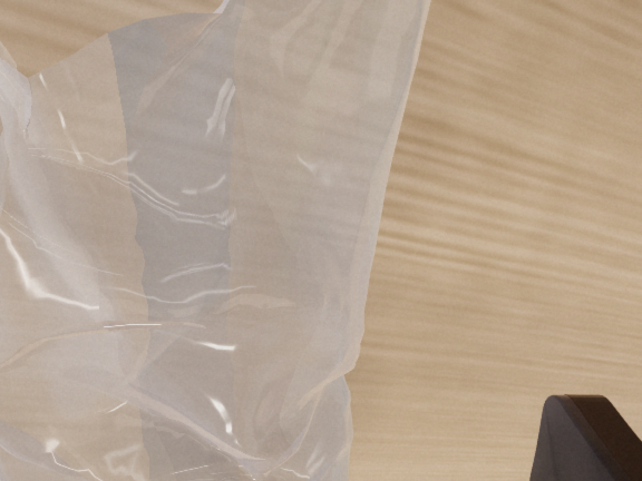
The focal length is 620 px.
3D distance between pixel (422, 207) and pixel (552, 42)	51 mm
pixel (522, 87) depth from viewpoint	158 mm
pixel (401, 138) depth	154 mm
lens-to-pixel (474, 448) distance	234 mm
